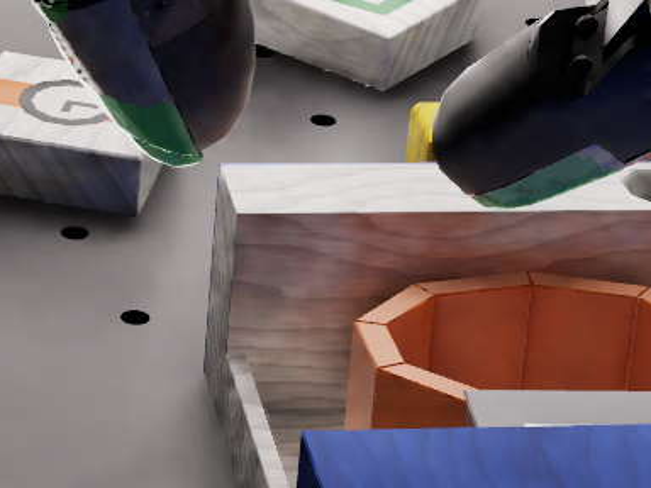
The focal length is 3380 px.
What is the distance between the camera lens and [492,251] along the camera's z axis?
20.77 inches

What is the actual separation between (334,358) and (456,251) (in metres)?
0.026

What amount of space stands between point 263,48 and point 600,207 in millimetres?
146

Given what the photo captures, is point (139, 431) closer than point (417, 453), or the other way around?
point (417, 453)

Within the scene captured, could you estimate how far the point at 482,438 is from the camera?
17.75 inches

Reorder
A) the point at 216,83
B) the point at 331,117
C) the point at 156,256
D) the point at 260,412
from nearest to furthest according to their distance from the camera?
the point at 216,83, the point at 260,412, the point at 156,256, the point at 331,117

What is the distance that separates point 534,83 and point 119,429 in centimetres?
12.1

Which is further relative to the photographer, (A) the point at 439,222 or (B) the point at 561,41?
(A) the point at 439,222

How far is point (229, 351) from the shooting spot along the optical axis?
0.527 metres

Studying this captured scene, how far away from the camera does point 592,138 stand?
44.2 cm

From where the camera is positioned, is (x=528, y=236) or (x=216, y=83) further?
(x=528, y=236)

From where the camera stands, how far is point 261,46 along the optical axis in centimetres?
65.9

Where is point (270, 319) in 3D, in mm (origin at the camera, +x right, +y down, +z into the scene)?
(-9, 12, 526)

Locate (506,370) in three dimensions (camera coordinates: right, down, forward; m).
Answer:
(0.028, 0.020, 0.531)

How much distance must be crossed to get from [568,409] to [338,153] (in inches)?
5.64

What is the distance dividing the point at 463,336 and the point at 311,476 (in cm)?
8.7

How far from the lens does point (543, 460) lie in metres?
0.447

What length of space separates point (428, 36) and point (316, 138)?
38mm

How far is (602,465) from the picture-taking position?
447 mm

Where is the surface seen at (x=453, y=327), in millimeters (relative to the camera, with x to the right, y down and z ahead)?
(20, 13, 524)

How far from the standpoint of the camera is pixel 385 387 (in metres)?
0.496

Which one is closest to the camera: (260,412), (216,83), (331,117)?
(216,83)

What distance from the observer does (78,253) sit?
58.0cm
